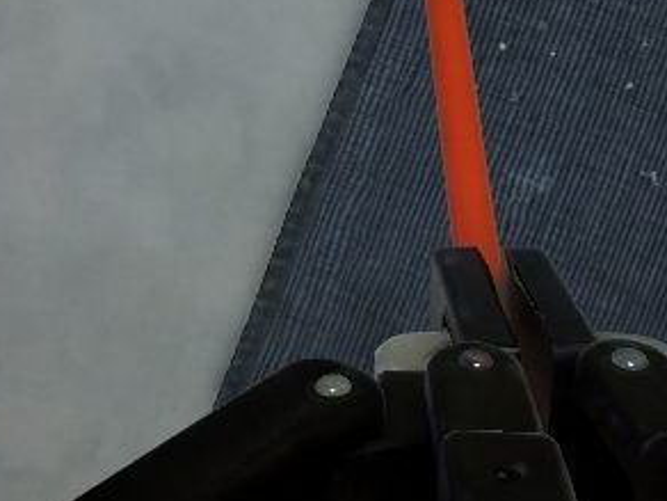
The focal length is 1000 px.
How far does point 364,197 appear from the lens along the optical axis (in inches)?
15.44

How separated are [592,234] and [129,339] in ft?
0.62

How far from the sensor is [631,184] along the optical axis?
1.303 ft

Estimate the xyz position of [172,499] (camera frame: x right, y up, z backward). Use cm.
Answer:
(-1.6, -2.4, -10.0)

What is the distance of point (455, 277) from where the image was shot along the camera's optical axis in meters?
0.15

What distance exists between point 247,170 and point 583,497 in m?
0.28

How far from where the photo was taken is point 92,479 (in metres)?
0.40

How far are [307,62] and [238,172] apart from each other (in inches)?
2.02

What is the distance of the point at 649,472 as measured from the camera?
4.17 inches

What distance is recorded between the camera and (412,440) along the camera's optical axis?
0.397 ft

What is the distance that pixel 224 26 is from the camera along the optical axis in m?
0.39

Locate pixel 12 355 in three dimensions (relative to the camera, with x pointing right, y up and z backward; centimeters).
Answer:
(-12.7, -4.1, -39.6)

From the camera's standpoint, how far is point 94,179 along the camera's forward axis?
1.280ft

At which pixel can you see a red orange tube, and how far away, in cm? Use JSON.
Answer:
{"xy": [446, 12], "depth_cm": 20.8}
